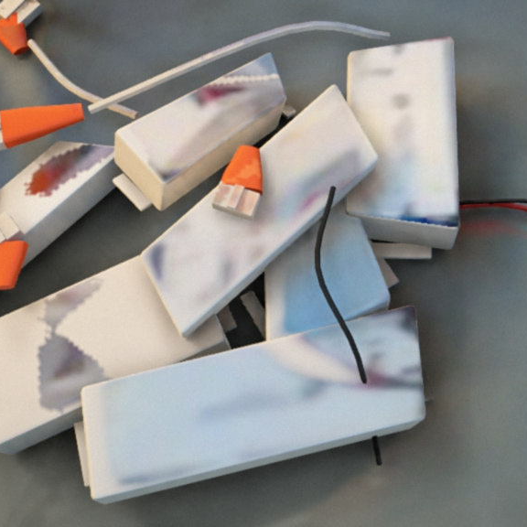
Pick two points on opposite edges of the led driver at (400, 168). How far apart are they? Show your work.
True span ≈ 9.5 cm
Endpoints: (396, 44), (404, 258)
Apparent span = √((404 - 396)² + (258 - 44)²) = 214 px
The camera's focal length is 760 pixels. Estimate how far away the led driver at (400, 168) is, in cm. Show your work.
Depth = focal length · true span / apparent span = 760 · 9.5 / 214 = 33.7 cm
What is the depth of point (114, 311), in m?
0.316
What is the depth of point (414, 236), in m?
0.323
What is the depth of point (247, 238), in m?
0.304
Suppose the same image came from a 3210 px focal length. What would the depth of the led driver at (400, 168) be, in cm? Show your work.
Depth = focal length · true span / apparent span = 3210 · 9.5 / 214 = 142.5 cm
